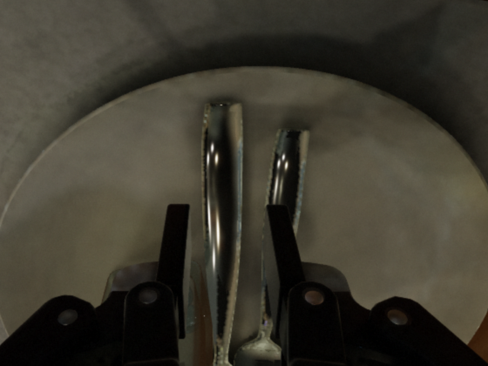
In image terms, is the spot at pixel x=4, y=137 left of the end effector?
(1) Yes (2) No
1
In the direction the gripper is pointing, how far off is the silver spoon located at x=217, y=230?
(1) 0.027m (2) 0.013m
1
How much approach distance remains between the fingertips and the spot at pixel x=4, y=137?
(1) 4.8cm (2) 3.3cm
1
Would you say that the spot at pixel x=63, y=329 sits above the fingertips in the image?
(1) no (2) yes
1
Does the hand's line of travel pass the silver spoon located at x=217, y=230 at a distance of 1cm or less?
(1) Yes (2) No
2
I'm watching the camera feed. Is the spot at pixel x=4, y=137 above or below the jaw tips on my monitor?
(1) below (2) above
2
